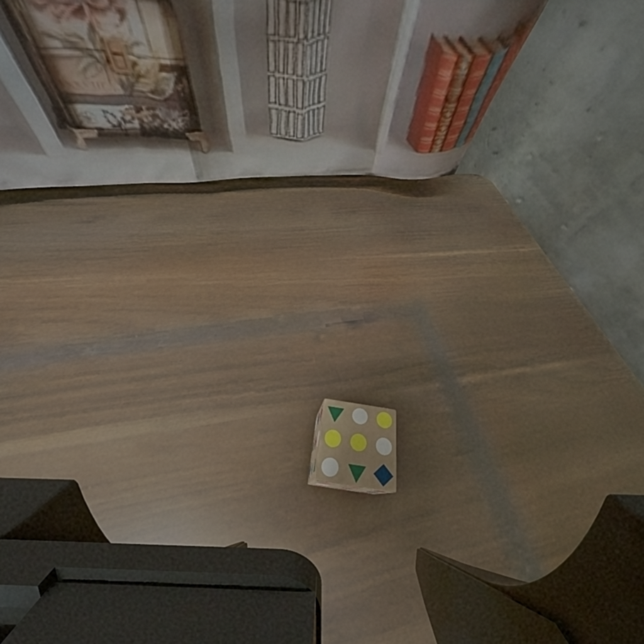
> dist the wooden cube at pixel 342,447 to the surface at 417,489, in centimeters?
9.6 centimeters.
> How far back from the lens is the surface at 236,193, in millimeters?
418 millimeters.
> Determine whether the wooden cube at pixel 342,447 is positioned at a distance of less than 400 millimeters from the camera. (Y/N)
Y.
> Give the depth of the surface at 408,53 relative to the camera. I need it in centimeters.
30.9 centimeters.
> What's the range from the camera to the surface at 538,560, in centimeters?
24.2 centimeters.
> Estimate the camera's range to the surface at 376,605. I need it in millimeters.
216 millimeters.
